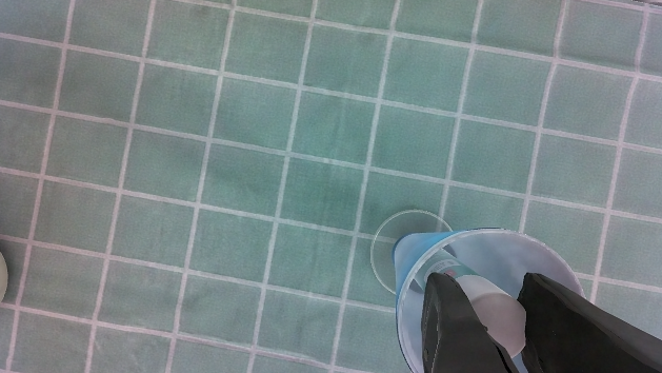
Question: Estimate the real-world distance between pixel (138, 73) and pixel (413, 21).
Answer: 16.4 centimetres

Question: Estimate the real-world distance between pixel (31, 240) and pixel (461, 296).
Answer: 25.4 centimetres

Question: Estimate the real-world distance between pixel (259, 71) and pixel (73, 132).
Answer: 11.7 centimetres

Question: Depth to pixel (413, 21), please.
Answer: 23.7 centimetres

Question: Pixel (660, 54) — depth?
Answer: 23.5 centimetres

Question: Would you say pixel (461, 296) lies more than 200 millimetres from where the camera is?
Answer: Nope

